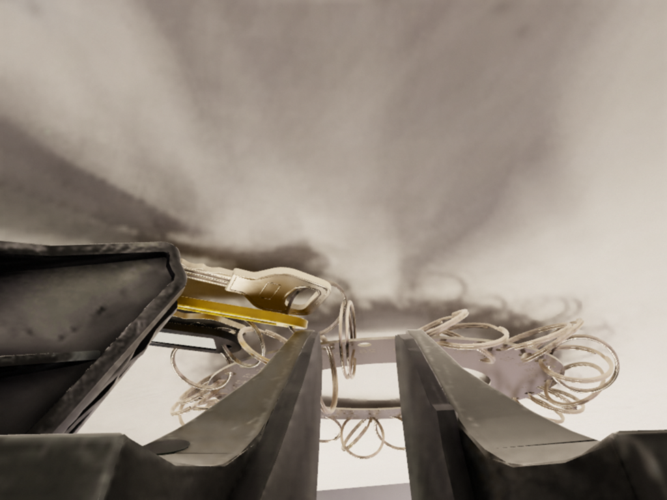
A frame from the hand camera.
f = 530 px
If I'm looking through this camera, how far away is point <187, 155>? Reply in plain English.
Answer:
The z-distance from the camera to point <187, 155> is 10.6 centimeters.
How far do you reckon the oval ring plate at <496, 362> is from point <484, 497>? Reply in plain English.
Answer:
The oval ring plate at <496, 362> and point <484, 497> sit about 11.9 centimeters from each other.
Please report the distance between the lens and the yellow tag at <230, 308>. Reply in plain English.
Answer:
The picture puts the yellow tag at <230, 308> at a depth of 14.0 centimeters.
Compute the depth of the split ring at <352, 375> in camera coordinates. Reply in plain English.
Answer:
In this image, the depth of the split ring at <352, 375> is roughly 15.0 centimeters.
